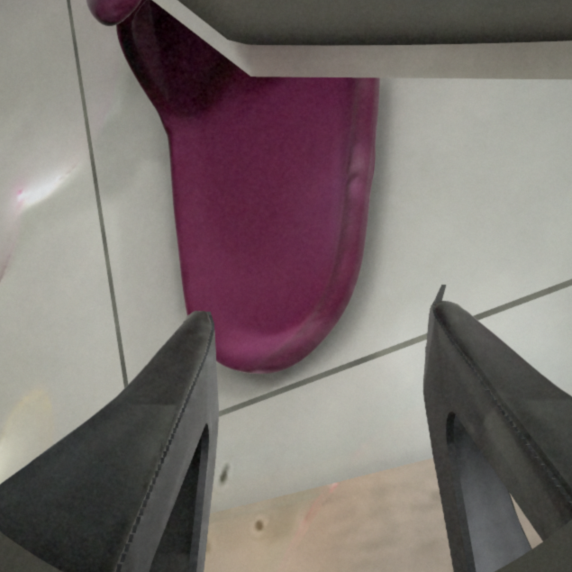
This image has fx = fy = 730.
Prompt: Give me the range from the camera to the point at (237, 295). Report lengths in m. Number only.
Response: 0.279

Prompt: what is distance of the point at (236, 265) to the camera
Report lengths in m. Number only.
Response: 0.283

Prompt: If I'm looking through this camera, how far away is the point at (525, 268) (m)? Number only.
Response: 0.254

Prompt: Measure how much further back the point at (161, 16) is relative to the point at (219, 449). Report lengths in m. Number only.
Response: 0.060

Prompt: Distance, the point at (237, 295) to the point at (182, 38) (m)? Number only.
Response: 0.131

Prompt: Estimate the distance between the camera and the point at (182, 38). Report lengths in m. Number only.
Response: 0.332

Prompt: Estimate the camera's range to the point at (131, 22). Report lengths in m. Number only.
Response: 0.291

